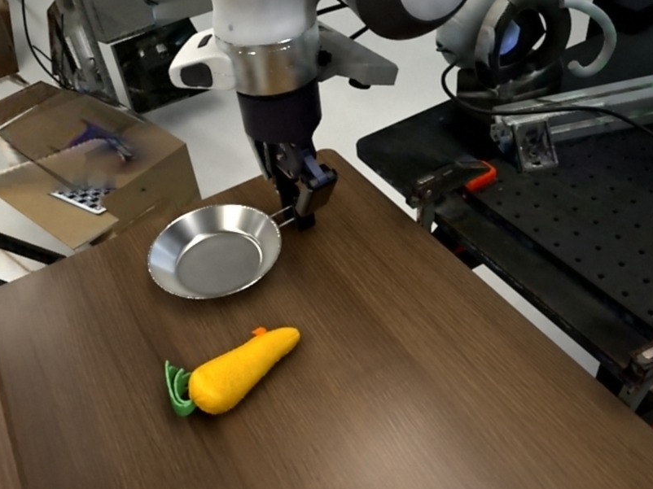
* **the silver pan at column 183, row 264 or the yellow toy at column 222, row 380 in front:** the yellow toy
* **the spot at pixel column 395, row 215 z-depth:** 0.693 m
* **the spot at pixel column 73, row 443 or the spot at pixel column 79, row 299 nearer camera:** the spot at pixel column 73, row 443
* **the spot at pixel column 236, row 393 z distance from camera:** 0.520 m
